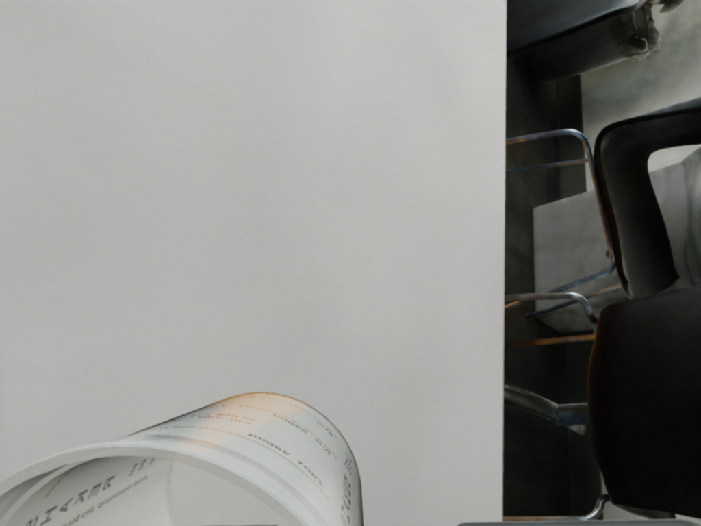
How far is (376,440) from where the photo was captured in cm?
41.4

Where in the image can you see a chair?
(639, 249)

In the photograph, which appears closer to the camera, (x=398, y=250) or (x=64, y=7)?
(x=64, y=7)

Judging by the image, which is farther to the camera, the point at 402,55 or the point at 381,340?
the point at 402,55

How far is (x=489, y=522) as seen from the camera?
0.050 metres

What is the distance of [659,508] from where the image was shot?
1.260 metres

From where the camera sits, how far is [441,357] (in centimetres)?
48.7

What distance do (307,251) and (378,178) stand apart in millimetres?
97

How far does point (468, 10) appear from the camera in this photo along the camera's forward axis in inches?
24.78

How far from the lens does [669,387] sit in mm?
1288

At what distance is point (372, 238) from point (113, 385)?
21.0cm

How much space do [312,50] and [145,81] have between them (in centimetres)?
13.9

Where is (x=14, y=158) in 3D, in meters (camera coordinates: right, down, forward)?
(-0.134, -0.042, 0.272)

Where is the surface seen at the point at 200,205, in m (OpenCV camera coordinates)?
(-0.075, -0.029, 0.341)

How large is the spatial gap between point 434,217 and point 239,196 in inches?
7.67

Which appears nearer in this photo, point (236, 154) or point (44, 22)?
point (44, 22)

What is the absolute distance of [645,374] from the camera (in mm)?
1332

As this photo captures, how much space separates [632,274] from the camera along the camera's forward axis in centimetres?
177.0
